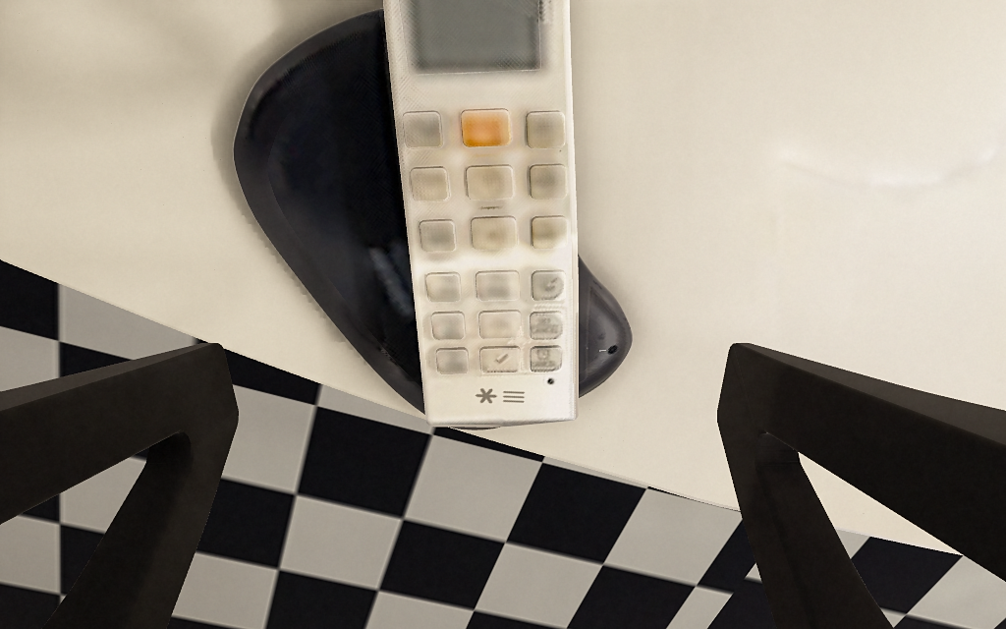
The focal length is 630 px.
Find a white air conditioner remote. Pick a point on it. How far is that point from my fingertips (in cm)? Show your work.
Where the fingertips would meet: pixel (477, 379), depth ≈ 9.8 cm
White air conditioner remote: pixel (479, 344), depth ≈ 17.7 cm
Ahead = object depth - fingertip depth = 17.7 - 9.8 = 7.9 cm
Right of the fingertips ≈ -0.3 cm
Down from the fingertips ≈ -0.2 cm
Distance = √(ahead² + right² + down²) = √(7.9² + (-0.3)² + (-0.2)²) = 7.9 cm
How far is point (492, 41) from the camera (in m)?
0.142
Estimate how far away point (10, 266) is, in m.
1.008
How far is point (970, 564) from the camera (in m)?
1.345
